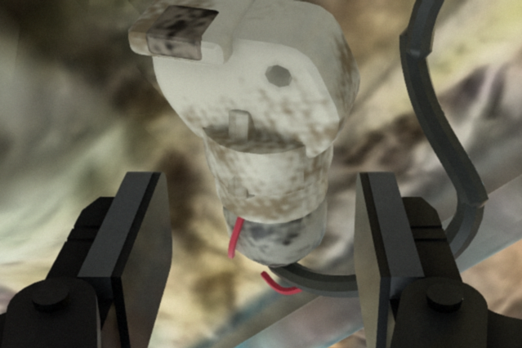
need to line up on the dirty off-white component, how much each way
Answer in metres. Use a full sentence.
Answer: To aim the arm at the dirty off-white component, jog it 0.007 metres right and 0.024 metres up.
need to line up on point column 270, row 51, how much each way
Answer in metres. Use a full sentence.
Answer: To aim the arm at point column 270, row 51, jog it 0.002 metres right and 0.028 metres up.
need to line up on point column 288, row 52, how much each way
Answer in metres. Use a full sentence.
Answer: To aim the arm at point column 288, row 52, jog it 0.005 metres right and 0.028 metres up.
